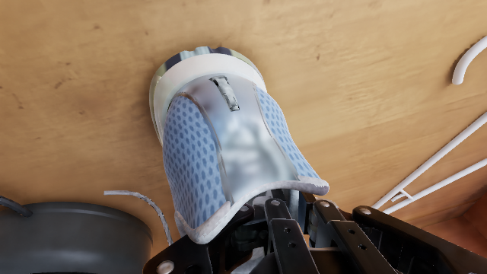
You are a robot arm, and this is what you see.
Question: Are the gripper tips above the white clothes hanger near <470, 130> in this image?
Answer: Nope.

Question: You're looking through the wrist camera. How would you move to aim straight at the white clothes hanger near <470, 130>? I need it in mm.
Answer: Right: 231 millimetres, up: 27 millimetres.

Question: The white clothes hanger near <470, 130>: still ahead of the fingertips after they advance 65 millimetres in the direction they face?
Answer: Yep.

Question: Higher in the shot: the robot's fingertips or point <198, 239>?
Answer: The robot's fingertips.

